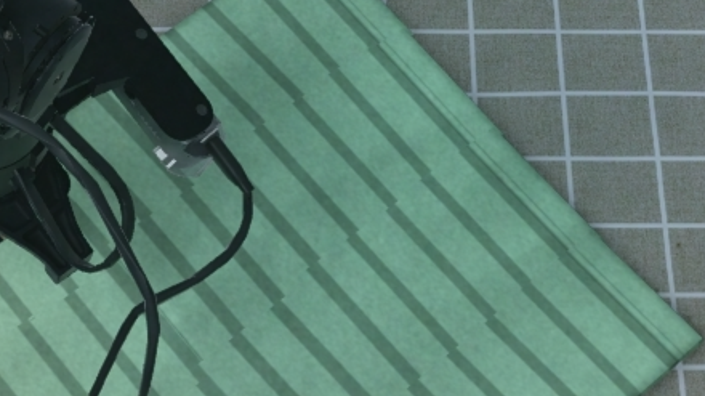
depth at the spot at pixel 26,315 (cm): 85.4
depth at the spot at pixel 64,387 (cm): 83.8
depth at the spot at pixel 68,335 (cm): 85.0
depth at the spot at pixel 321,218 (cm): 88.2
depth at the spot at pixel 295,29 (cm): 93.4
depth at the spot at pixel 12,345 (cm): 84.7
